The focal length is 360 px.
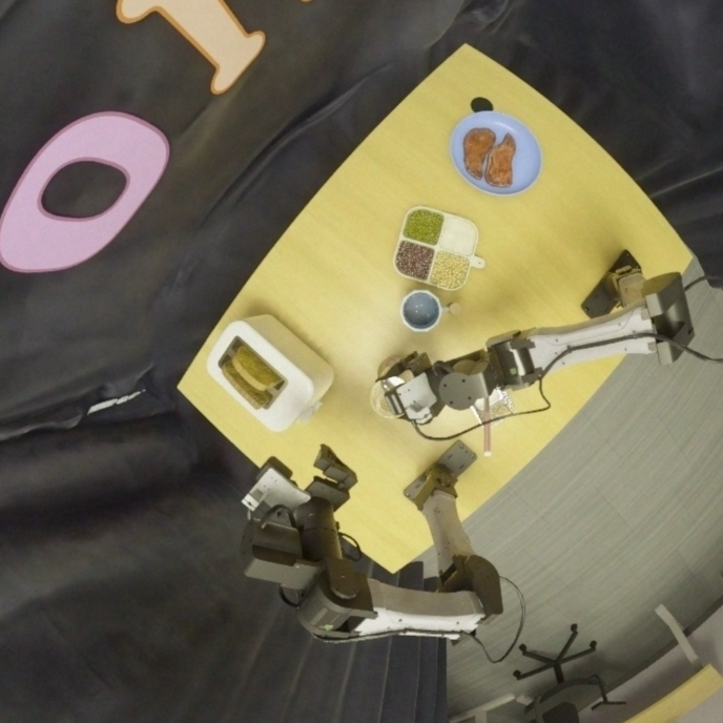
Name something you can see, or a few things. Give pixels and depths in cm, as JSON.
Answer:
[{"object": "light blue plate", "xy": [523, 177], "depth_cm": 69.8}, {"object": "light blue mug", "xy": [418, 308], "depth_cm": 78.9}, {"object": "brown steak", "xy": [498, 174], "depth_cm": 69.5}, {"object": "white toaster", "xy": [291, 398], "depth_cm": 69.5}]

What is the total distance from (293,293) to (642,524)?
2191 mm

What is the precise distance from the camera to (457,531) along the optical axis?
587mm

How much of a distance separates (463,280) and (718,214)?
1.342 m

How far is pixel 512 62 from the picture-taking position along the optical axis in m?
1.082

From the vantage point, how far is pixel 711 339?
4.224 ft

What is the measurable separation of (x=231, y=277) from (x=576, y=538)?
6.887 feet

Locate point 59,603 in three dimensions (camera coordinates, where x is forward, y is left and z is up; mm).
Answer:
(402, 565, -458)

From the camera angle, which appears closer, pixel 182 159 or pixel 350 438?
pixel 182 159

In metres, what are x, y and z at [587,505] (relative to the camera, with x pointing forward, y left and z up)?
(1.536, -1.184, -0.747)

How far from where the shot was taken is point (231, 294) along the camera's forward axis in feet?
4.324

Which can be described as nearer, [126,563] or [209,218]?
[126,563]

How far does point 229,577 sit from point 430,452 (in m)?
0.666

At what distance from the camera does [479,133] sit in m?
0.683

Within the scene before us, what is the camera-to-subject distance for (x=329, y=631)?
0.334 meters

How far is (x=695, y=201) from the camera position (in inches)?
36.87

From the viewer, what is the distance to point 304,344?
0.832 m

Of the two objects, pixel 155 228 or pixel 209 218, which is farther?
pixel 209 218
